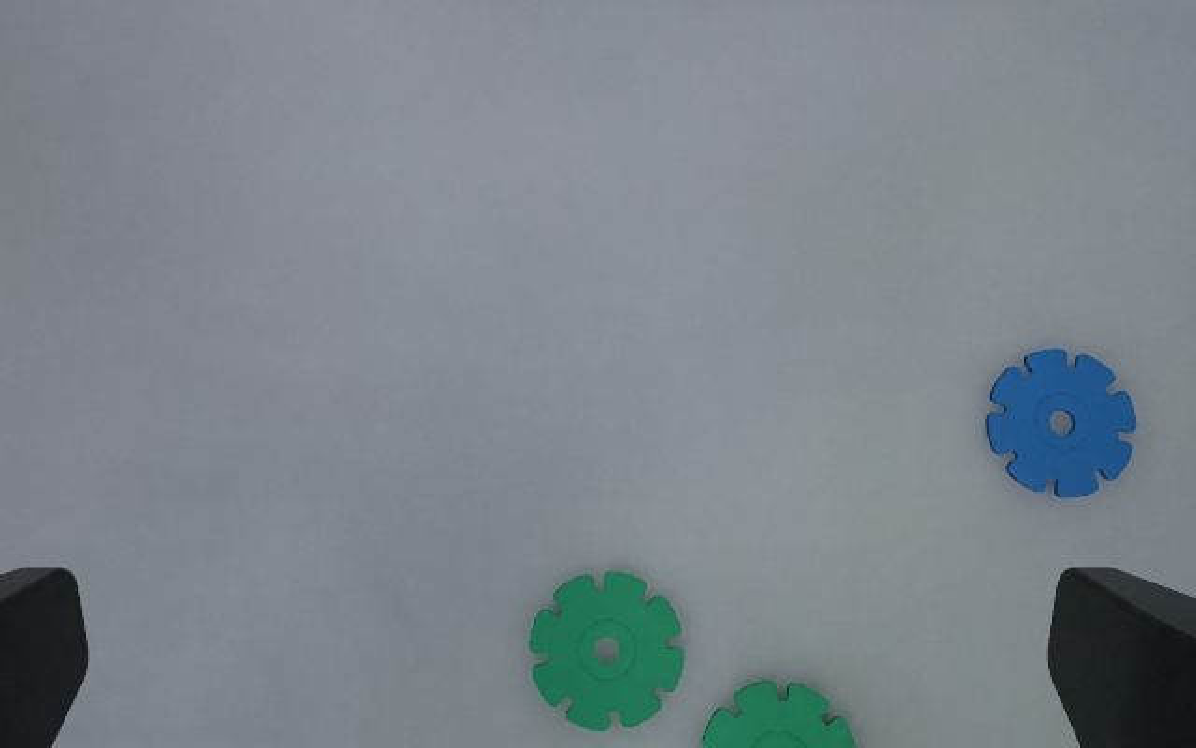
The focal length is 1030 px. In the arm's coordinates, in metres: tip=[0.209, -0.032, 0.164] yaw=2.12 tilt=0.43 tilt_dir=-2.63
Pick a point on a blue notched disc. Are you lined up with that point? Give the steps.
Blue notched disc: at (1105, 412)
Where the gripper would land: (576, 567)
Gap right in the image ≈ 0.118 m
Gap up in the image ≈ 0.034 m
Image right, in the arm's axes = (cos(yaw), sin(yaw)) = (cos(2.12), sin(2.12)) = (-0.522, 0.853)
Image up, in the arm's axes = (-sin(yaw), cos(yaw)) = (-0.853, -0.522)
Move = gap right × image right + gap up × image up = 0.118 × (-0.522, 0.853) + 0.034 × (-0.853, -0.522) = (-0.091, 0.083) m
New position = tip + move = (0.209, -0.032) + (-0.091, 0.083) = (0.118, 0.051) m
Distance to move = √((-0.091)² + 0.083²) = 0.123 m
Lined up (within 0.02 m)? 0.123 ≥ 0.02, so no
